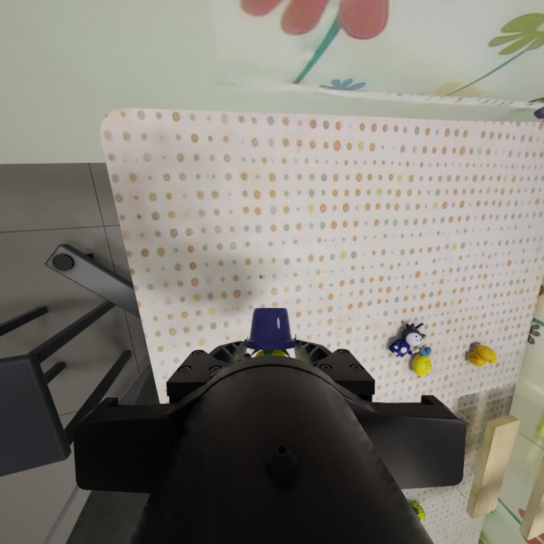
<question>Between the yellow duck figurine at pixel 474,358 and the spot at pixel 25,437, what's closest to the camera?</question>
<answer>yellow duck figurine at pixel 474,358</answer>
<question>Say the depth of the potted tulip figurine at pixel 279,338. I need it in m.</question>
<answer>0.157</answer>
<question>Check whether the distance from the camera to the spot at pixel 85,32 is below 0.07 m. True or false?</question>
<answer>false</answer>
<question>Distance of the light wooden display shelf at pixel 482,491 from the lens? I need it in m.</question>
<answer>0.361</answer>
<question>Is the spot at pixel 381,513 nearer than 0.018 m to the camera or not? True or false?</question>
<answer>false</answer>
